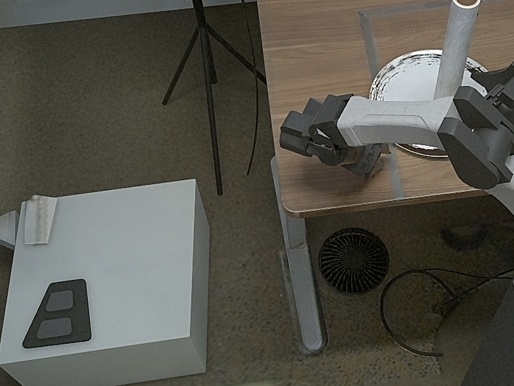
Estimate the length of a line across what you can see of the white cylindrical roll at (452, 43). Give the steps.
Physical size ≈ 4.5 cm
Edge pixels: (443, 42), (469, 47)
Apparent size = √((469 - 443)² + (47 - 42)²) = 26 px
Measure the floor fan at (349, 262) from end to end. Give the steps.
Physical size ≈ 20.8 cm
Edge pixels: (318, 262), (389, 262)
Apparent size = 389 - 318 = 71 px
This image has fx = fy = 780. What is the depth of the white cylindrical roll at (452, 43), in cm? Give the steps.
Distance = focal length · physical size / apparent size = 780 · 4.5 / 26 = 135.0 cm
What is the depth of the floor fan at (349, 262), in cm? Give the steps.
Distance = focal length · physical size / apparent size = 780 · 20.8 / 71 = 228.5 cm
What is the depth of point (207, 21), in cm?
282.0
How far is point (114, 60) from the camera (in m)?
2.739
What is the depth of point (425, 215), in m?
2.421
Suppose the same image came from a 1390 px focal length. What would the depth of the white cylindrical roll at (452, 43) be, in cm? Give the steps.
Distance = focal length · physical size / apparent size = 1390 · 4.5 / 26 = 240.6 cm
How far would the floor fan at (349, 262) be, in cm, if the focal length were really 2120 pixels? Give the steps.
Distance = focal length · physical size / apparent size = 2120 · 20.8 / 71 = 621.1 cm
